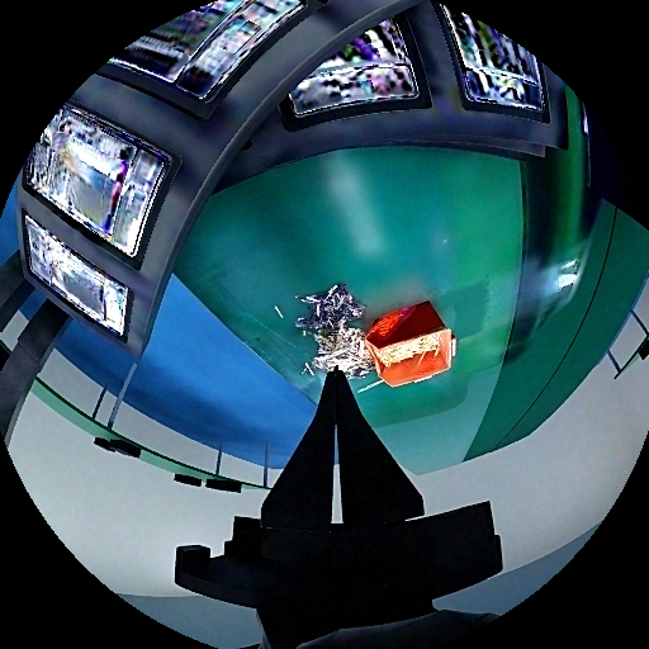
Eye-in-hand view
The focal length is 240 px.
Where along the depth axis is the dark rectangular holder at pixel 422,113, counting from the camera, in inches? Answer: 3.4
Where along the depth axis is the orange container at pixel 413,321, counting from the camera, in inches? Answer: 12.6
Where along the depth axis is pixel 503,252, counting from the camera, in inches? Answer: 10.6
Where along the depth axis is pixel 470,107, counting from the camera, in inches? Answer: 3.2
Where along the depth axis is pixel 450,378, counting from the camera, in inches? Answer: 20.0
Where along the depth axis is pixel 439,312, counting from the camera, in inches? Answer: 13.9
